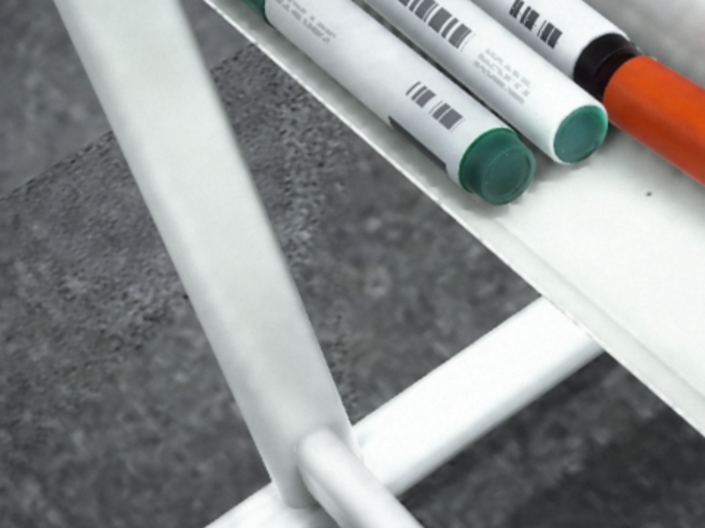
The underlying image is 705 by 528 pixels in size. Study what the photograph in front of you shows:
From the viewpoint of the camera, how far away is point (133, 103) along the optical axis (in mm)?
1034

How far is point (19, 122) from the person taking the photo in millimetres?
1801

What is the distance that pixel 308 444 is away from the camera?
123.2 centimetres

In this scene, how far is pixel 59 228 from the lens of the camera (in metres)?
1.69

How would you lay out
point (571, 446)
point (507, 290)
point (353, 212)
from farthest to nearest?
1. point (353, 212)
2. point (507, 290)
3. point (571, 446)

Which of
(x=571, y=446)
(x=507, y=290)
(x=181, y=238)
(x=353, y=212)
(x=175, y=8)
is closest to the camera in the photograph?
(x=175, y=8)

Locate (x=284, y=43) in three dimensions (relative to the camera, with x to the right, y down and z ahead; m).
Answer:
(-0.017, -0.057, 0.523)

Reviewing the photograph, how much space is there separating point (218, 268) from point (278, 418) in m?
0.13

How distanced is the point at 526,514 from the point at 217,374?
0.28 meters

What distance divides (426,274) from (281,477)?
333mm

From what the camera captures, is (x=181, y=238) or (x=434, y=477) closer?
(x=181, y=238)

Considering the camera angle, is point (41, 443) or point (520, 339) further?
point (41, 443)

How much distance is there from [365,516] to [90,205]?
1.953 feet

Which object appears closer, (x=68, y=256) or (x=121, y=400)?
(x=121, y=400)

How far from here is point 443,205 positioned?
0.46 meters

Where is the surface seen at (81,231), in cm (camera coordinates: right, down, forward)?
(-22.3, -2.7, 168.0)

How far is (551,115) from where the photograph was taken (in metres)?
0.46

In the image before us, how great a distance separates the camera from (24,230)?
1.70 meters

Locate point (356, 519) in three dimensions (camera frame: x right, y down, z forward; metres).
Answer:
(0.003, 0.150, 1.192)

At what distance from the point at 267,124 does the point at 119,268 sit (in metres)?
0.18

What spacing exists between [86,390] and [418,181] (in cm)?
111.6

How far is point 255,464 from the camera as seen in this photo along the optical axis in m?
1.46

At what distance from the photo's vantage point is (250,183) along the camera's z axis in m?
1.11
